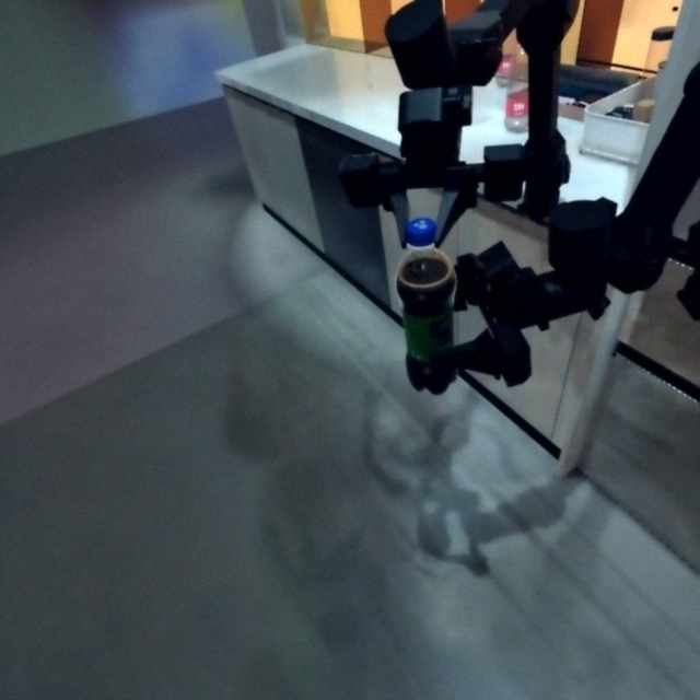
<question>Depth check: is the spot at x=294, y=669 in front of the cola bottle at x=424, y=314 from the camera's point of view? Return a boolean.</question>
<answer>False</answer>
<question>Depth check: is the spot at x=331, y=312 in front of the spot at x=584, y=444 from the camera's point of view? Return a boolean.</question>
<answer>False</answer>
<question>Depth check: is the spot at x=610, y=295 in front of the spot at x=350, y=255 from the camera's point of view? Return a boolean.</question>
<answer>True</answer>
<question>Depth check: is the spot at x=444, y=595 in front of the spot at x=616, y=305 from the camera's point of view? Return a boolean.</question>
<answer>False</answer>
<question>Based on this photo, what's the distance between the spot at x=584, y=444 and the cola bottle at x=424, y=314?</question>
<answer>Straight line: 1061mm.</answer>
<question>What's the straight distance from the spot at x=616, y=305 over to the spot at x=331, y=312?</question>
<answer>They're about 1374mm apart.</answer>
